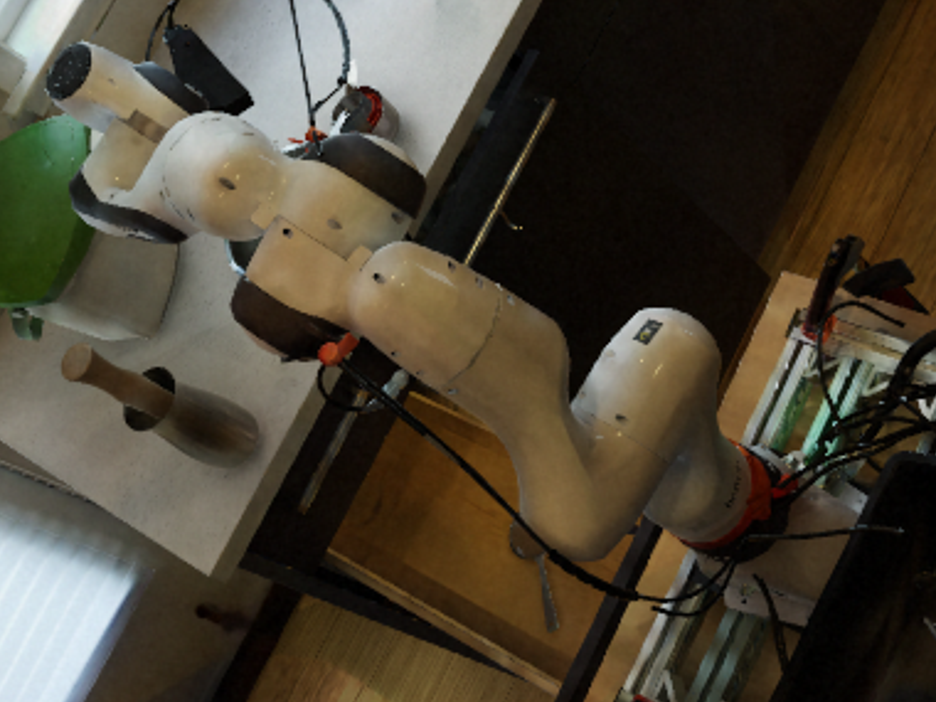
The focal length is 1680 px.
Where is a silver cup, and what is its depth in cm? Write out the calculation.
Position in the image: (195, 415)
Opposite edges: (178, 450), (207, 389)
Size in pixels = √((207 − 178)² + (450 − 389)²) = 68 px
Actual size ≈ 8.1 cm
Depth = focal length × actual size / size in pixels = 1680 × 8.1 / 68 = 200.1 cm
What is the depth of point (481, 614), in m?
2.192
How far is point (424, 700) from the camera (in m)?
2.898
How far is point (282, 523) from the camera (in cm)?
214.3
